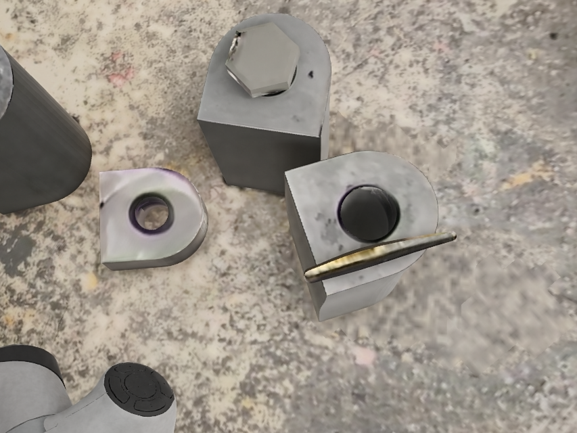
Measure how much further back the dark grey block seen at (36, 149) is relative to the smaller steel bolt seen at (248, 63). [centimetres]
About 14 centimeters.
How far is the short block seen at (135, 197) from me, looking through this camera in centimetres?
Approximately 110 centimeters.
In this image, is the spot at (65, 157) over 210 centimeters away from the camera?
Nope
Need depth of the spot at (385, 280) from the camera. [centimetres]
It's 86 centimeters away.
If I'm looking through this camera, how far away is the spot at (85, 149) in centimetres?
Depth: 115 centimeters.
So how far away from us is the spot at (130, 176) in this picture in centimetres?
111 centimeters.
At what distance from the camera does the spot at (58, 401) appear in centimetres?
Roughly 76 centimeters.
